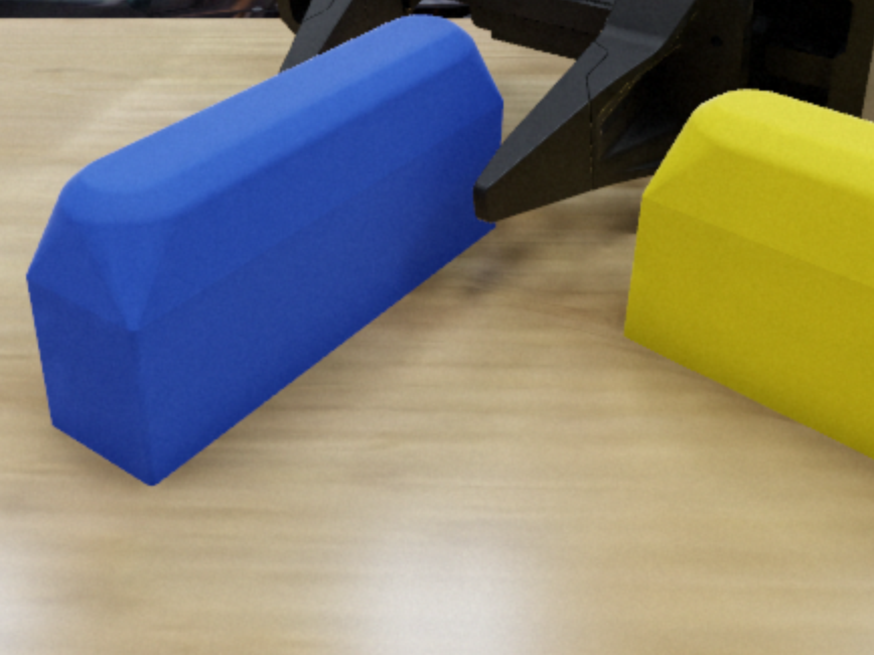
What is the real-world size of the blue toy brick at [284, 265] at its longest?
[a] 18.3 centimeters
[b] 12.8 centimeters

b

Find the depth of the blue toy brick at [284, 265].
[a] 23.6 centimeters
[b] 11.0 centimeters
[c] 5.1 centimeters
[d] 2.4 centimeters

a

